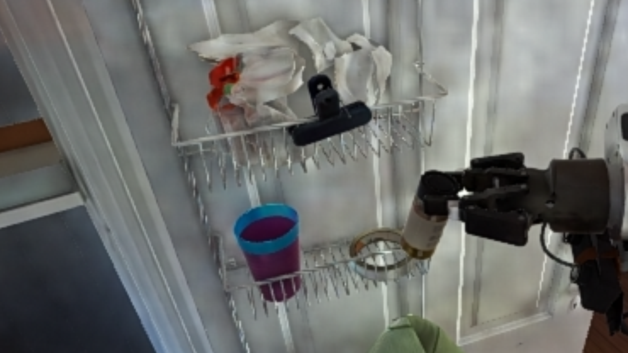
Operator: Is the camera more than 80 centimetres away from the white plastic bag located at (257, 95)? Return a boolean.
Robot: False
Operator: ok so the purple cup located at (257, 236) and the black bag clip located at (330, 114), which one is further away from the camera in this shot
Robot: The purple cup
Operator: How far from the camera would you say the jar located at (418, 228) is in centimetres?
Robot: 48.8 centimetres
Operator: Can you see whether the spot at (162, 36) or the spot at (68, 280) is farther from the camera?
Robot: The spot at (68, 280)
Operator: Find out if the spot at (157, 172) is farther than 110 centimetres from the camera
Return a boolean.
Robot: False
